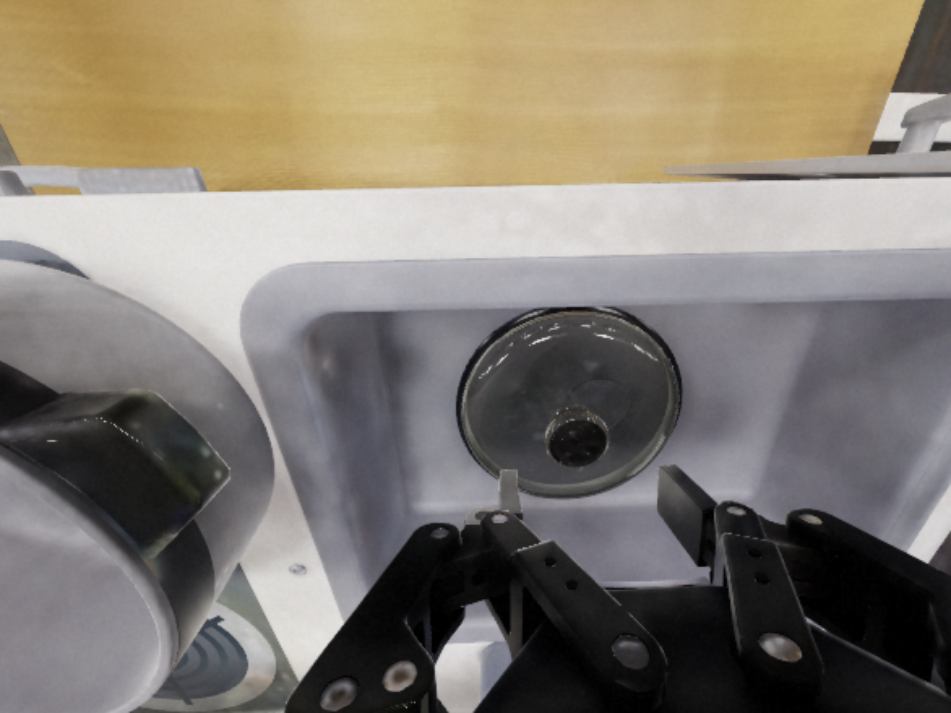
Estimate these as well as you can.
With 0.04 metres more along my pointing direction, would I still be short of the black lid at (557, 379)?
no
What's the left-right and up-down distance between where the gripper is pointing and the black lid at (557, 379)? Use metres. Tell me briefly.
Move the gripper 0.009 metres left and 0.042 metres up.
Is the gripper's aim off pixel (458, 416) by no more than 0.046 metres?
no
Across and up/down, how far is pixel (680, 171) from where the TCP is pointing? Use metres. Tell me briefly.
0.168 metres right and 0.234 metres up should do it.
